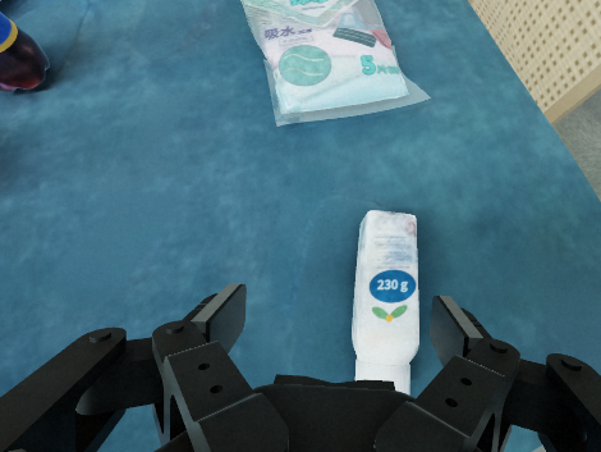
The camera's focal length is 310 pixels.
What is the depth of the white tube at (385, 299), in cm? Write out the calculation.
Real size ≈ 11.4 cm
Edges: (385, 211), (385, 364)
Size in the image = 364 - 211 = 153 px
Distance from the camera = focal length × real size / size in the image = 310 × 11.4 / 153 = 23.1 cm
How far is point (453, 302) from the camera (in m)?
0.130
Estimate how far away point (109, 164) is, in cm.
29.0
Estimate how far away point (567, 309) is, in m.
0.293
